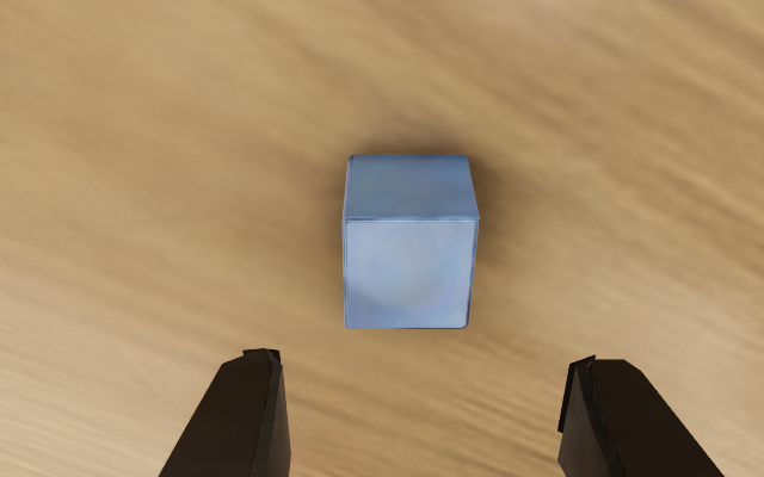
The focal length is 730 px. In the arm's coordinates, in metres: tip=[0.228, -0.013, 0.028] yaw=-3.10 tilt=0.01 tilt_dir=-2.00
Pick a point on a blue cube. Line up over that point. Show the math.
Blue cube: at (387, 270)
Spot straight below the gripper: (418, 307)
Error right in the picture ~ -0.007 m
Error up in the picture ~ 0.009 m
Picture right, in the arm's axes = (cos(yaw), sin(yaw)) = (cos(-3.10), sin(-3.10)) = (-0.999, -0.042)
Picture up, in the arm's axes = (-sin(yaw), cos(yaw)) = (0.042, -0.999)
Move = error right * picture right + error up * picture up = -0.007 * (-0.999, -0.042) + 0.009 * (0.042, -0.999) = (0.007, -0.009) m
Goal = tip + move = (0.228, -0.013) + (0.007, -0.009) = (0.235, -0.022) m
Distance to move = sqrt(0.007**2 + (-0.009)**2) = 0.011 m
Lined up before the move (within 0.02 m)? 0.011 < 0.02, so yes
